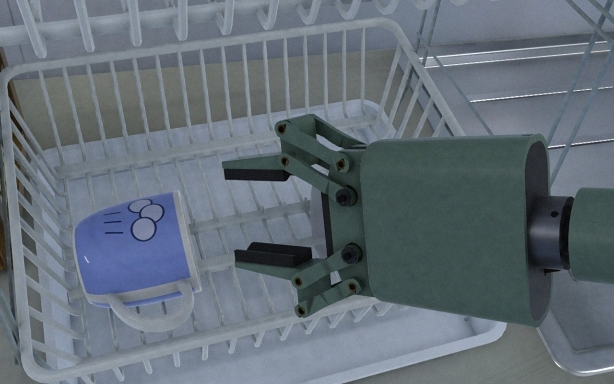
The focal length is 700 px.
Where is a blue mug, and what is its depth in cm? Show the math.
Location: (157, 239)
Edge pixels: (122, 202), (152, 332)
Size in the image = sqrt((152 - 122)**2 + (332 - 202)**2) = 133 px
Actual size ~ 10.4 cm
Distance = focal length * actual size / size in the image = 700 * 10.4 / 133 = 54.7 cm
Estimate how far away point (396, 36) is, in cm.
72.2
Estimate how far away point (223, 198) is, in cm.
73.4
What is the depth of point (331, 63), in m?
0.915
